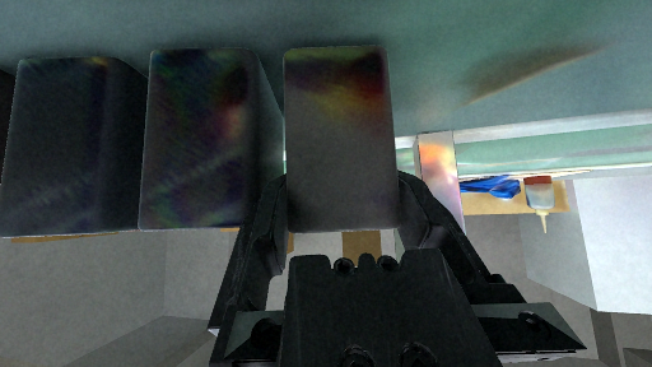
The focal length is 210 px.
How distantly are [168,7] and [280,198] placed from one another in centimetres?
9.1

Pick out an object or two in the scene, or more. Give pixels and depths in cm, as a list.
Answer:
- blue rag (498,184): 69.4 cm

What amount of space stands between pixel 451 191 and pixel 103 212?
0.28m

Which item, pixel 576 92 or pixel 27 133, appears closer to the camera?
pixel 27 133

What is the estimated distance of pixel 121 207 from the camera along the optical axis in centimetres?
10.5

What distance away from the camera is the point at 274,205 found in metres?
0.08

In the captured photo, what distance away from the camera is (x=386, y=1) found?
3.41 inches

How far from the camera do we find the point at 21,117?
0.10 m

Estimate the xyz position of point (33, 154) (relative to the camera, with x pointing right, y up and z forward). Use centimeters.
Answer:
(-14.2, 1.4, 10.0)

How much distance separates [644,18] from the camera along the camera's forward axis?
0.10 meters

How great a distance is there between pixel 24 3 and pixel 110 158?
2.50 inches

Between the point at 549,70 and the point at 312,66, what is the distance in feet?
0.53

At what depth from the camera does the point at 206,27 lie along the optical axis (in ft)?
0.31

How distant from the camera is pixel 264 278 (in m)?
0.08

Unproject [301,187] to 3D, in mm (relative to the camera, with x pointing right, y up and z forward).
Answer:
(-11, -2, 95)

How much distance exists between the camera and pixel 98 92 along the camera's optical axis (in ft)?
0.34

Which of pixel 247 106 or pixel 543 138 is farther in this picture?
pixel 543 138

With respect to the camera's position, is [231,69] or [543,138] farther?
[543,138]
